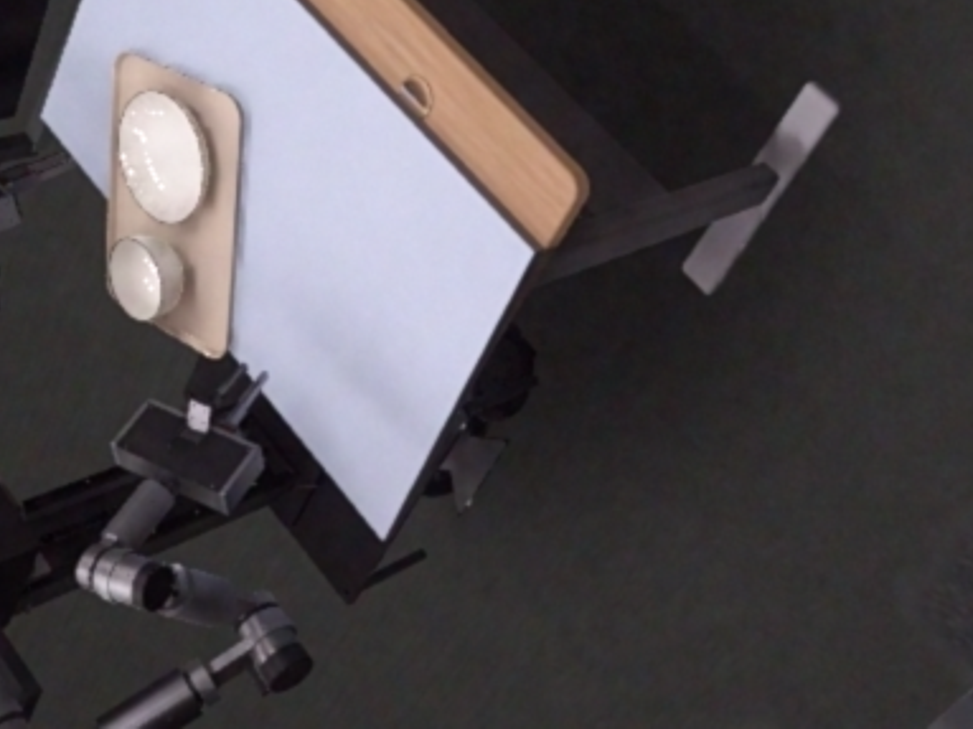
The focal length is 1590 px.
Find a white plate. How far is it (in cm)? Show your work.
Location: (163, 146)
Edges: (162, 92), (162, 223)
Span in the image = 223 - 92 = 131 px
True span ≈ 17.9 cm
Distance = focal length * true span / span in the image = 1590 * 17.9 / 131 = 217.3 cm
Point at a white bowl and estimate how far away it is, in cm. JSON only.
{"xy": [138, 262], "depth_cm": 220.5}
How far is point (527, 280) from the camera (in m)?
1.798
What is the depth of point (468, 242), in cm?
182.1
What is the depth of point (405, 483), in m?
1.977
